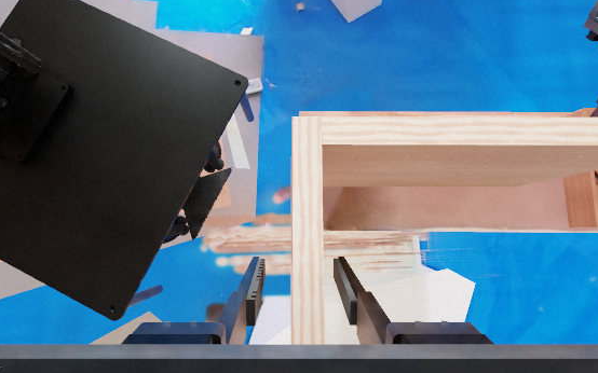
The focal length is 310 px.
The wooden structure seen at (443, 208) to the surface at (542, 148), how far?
~0.142 meters.
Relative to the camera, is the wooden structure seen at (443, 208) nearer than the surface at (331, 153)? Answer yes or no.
No.
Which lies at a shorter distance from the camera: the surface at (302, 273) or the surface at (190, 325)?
The surface at (190, 325).
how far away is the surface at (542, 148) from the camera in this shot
~0.165 meters.
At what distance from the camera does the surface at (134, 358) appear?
~0.071 meters.
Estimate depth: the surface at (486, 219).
~0.300 meters.
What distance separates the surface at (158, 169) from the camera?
~0.567 meters.
